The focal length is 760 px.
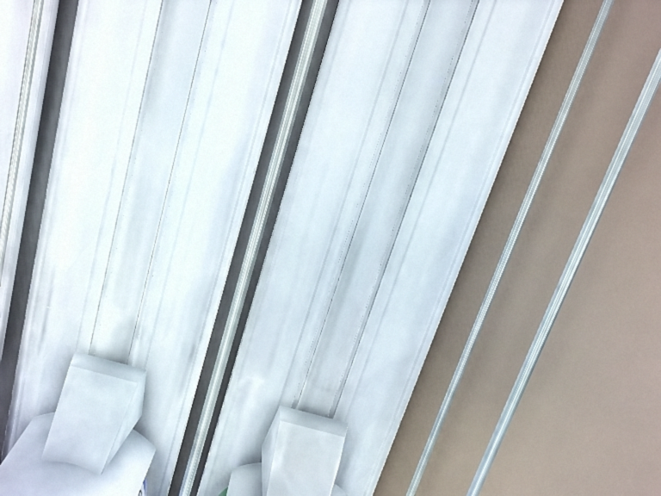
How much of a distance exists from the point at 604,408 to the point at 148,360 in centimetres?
17.1

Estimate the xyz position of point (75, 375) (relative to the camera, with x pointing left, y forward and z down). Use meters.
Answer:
(0.088, 0.262, 0.044)

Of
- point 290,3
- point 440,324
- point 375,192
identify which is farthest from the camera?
point 440,324

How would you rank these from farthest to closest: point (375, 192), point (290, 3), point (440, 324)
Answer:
point (440, 324) → point (375, 192) → point (290, 3)

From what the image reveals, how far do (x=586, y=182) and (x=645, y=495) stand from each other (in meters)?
0.133

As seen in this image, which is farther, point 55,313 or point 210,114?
point 55,313

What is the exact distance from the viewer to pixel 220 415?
0.913 feet

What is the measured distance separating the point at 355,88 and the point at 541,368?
126mm

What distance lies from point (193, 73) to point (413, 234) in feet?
0.289

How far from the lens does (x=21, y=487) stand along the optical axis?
0.237m

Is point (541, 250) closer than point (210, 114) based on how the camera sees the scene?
No

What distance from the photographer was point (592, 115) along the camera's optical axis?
0.248m

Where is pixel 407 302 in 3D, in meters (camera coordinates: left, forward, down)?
(-0.027, 0.262, 0.019)

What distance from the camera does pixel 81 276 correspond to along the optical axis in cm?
26.1

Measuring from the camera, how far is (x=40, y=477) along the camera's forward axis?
0.242 meters

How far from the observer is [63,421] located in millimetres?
255

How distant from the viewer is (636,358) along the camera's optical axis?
278 mm

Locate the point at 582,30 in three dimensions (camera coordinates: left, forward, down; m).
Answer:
(-0.080, 0.239, -0.069)

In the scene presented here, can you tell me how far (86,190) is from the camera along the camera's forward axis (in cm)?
25.0

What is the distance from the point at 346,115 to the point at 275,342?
84 millimetres

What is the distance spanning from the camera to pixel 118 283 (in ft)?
0.857

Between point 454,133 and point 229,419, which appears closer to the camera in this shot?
point 454,133
